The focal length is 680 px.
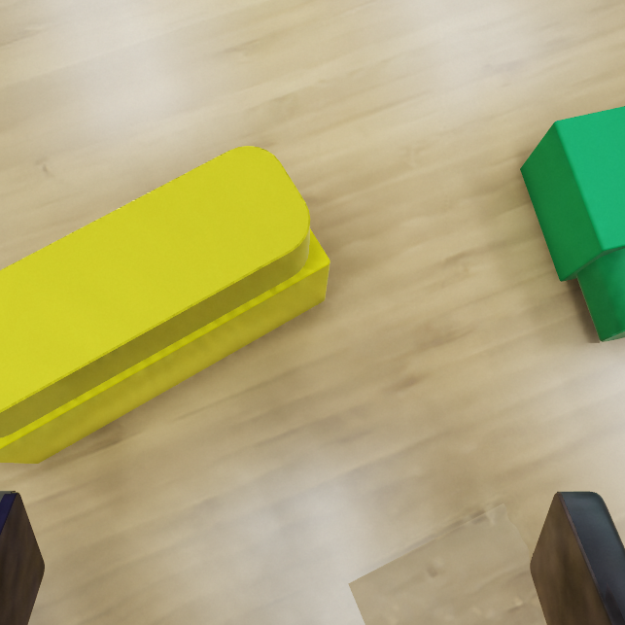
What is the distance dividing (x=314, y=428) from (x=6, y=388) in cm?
8.7

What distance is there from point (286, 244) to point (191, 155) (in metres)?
0.084

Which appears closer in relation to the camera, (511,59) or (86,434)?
(86,434)

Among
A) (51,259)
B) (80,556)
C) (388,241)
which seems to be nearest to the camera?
(51,259)

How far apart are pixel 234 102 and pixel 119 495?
4.97 inches

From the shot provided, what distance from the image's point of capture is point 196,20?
225mm

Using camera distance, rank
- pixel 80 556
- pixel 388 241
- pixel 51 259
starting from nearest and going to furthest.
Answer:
pixel 51 259, pixel 80 556, pixel 388 241

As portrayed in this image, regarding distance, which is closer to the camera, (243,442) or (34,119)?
(243,442)

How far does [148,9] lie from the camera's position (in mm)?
226

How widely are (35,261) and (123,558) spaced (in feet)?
0.291

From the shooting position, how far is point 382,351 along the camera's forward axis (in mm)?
201

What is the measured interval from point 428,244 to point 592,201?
1.93 inches

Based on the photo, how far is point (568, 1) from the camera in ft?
0.751

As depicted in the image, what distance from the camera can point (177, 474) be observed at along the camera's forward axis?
192 mm

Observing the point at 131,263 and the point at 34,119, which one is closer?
the point at 131,263

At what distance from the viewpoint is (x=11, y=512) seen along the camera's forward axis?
10.6 cm

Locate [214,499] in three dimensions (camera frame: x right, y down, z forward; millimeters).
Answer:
(-27, 51, 190)

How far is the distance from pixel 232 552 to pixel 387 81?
0.153 metres

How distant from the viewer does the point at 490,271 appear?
8.14 inches

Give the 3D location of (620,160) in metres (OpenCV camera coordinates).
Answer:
(0.082, -0.041, 0.181)

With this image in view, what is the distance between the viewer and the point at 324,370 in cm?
19.9

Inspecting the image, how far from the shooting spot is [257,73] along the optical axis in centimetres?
22.1

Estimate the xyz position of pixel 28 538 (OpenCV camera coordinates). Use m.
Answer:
(-0.047, 0.038, 0.114)
